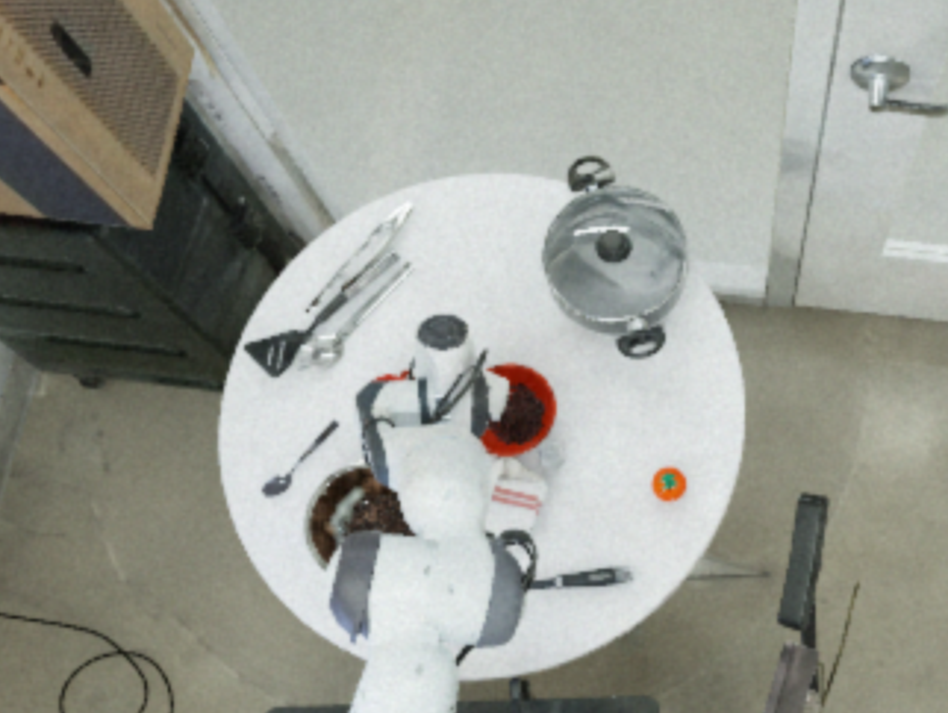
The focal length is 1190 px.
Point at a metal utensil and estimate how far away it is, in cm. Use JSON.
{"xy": [322, 352], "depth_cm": 208.8}
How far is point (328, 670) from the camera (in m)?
2.667
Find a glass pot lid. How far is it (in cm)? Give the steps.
Location: (593, 272)
Opposite edges: (541, 253), (688, 253)
Apparent size = 688 − 541 = 147 px
True size ≈ 24.6 cm
Depth = focal length × true size ÷ apparent size = 1190 × 24.6 ÷ 147 = 199.1 cm
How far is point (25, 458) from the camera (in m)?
2.854
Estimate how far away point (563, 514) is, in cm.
198.4
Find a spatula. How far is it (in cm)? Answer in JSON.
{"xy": [375, 272], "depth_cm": 210.3}
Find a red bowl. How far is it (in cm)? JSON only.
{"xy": [546, 390], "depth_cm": 200.1}
